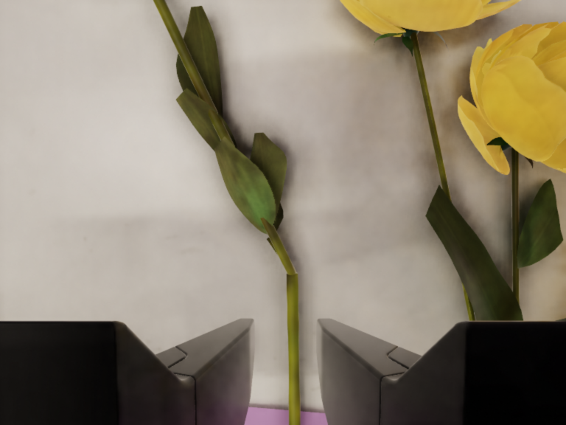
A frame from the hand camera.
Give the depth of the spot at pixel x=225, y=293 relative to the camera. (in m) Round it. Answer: 0.14 metres
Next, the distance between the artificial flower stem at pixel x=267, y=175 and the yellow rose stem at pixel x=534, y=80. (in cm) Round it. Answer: 8 centimetres
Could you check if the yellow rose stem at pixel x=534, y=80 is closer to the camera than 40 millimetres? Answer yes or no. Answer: no
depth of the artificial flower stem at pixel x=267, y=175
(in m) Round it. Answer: 0.13 metres
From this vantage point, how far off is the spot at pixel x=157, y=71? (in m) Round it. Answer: 0.13 metres
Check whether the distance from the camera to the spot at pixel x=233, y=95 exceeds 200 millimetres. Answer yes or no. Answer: no
